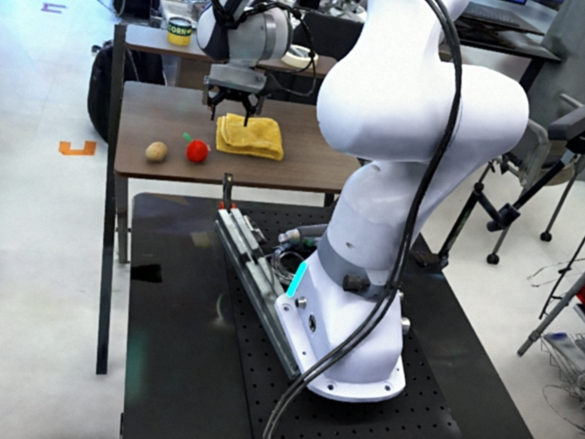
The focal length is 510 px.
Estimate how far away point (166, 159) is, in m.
1.19
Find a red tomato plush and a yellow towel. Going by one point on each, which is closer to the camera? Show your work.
Red tomato plush: pixel (200, 153), depth: about 118.0 cm
Yellow towel: pixel (258, 140), depth: about 131.5 cm
Compare the depths: 118.0 < 131.5
Answer: red tomato plush
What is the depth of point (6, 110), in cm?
241.5
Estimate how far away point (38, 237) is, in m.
1.85
